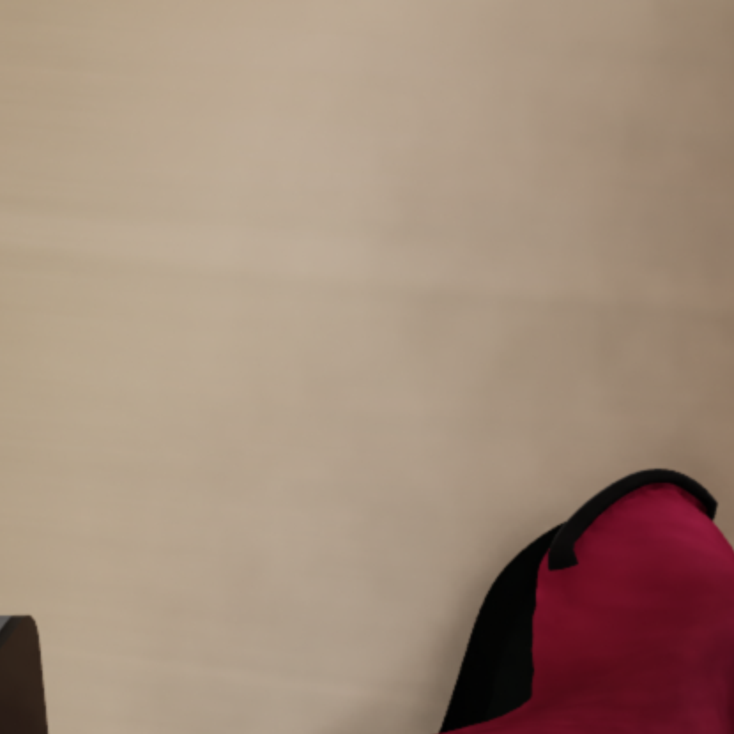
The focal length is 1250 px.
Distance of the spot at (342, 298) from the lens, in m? 0.311 m
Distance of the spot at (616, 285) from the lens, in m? 0.305 m
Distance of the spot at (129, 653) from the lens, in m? 0.286 m
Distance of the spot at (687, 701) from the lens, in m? 0.175 m
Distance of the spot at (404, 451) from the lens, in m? 0.296 m
